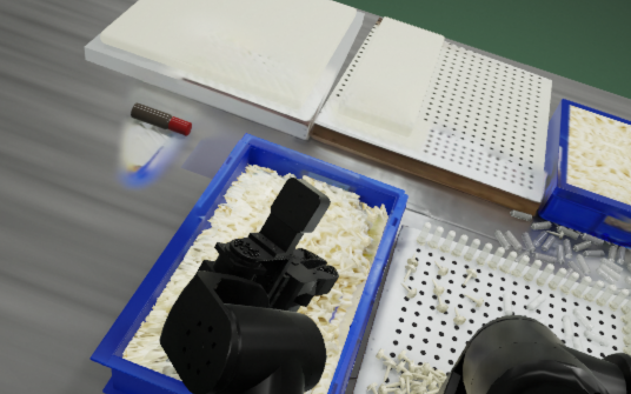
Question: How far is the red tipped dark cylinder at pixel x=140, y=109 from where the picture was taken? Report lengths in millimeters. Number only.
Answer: 1399

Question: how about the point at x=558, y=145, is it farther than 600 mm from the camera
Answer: Yes.

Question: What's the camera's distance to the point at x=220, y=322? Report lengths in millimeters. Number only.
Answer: 525

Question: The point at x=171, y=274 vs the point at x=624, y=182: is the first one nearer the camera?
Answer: Yes.

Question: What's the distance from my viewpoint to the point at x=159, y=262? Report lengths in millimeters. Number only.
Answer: 1044

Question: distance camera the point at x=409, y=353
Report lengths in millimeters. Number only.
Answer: 1065

